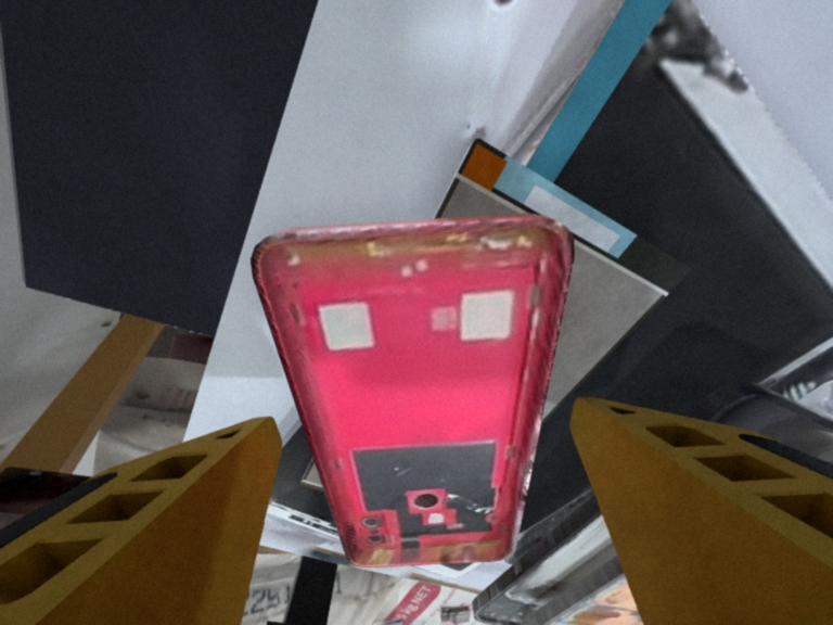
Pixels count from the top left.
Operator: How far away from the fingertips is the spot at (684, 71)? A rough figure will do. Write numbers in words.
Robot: Four inches
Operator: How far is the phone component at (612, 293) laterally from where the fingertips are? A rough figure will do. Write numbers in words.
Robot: Two inches to the right
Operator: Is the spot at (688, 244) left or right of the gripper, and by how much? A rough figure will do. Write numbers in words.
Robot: Three inches to the right
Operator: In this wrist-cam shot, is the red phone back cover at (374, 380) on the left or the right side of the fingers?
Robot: Left
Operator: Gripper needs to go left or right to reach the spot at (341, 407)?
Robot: Left
